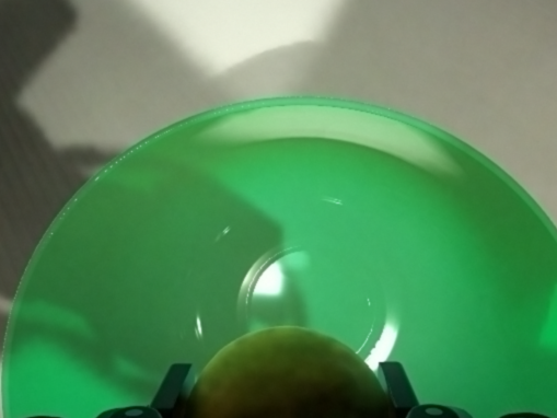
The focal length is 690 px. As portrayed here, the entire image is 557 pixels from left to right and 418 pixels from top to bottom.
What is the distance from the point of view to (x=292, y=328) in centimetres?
17.8

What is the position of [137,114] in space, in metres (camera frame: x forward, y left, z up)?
(0.249, 0.050, 0.034)

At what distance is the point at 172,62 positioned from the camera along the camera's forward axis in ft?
0.81

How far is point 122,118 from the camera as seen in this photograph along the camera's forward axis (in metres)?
0.25

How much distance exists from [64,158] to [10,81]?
32 mm

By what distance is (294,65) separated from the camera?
9.60 inches

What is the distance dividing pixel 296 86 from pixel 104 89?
0.07 metres

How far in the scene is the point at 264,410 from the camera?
15.8 centimetres

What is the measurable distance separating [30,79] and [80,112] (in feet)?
0.07

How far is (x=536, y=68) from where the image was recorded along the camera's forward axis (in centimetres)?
23.9

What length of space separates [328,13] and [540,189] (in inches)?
3.82

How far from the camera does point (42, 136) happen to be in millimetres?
252

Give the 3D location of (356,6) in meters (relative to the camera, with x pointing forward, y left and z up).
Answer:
(0.240, -0.027, 0.070)

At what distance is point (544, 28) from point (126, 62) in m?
0.15

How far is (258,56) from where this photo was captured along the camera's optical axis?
0.801 ft

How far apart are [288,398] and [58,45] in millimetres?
157

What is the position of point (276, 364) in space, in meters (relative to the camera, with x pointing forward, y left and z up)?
(0.163, 0.000, -0.037)

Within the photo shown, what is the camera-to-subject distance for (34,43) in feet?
0.81
